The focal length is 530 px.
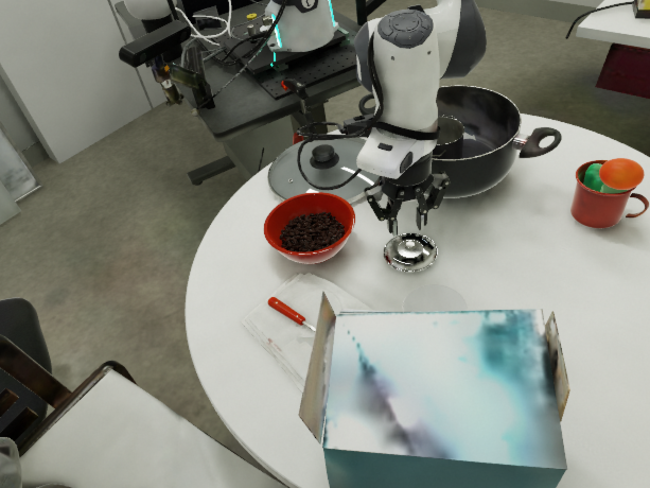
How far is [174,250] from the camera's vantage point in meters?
2.13

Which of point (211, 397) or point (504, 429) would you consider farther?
point (211, 397)

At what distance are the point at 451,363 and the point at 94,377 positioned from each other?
712 millimetres

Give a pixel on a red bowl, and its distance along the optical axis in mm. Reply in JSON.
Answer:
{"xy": [279, 213], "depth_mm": 983}

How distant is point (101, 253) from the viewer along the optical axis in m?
2.18

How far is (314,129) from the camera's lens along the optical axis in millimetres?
1238

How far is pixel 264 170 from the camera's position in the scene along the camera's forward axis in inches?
45.77

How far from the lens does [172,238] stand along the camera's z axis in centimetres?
218.5

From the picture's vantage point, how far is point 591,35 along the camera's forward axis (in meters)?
1.45

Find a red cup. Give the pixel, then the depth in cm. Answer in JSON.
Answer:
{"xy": [611, 206], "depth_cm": 88.1}

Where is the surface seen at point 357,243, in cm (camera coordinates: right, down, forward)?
(5.9, -0.1, 96.7)

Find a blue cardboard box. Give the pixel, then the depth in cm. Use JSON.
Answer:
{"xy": [420, 434], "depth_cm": 53.4}

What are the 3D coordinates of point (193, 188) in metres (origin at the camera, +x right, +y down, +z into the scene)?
(-0.596, -0.252, 2.409)

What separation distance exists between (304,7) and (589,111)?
170.0cm

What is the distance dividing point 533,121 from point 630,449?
719 mm

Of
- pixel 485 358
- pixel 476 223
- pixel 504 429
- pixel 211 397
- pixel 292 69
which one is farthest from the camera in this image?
pixel 292 69

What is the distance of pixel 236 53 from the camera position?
1.33 meters

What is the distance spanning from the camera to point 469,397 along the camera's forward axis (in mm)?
549

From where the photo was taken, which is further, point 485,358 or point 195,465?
point 195,465

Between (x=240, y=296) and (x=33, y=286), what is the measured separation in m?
1.55
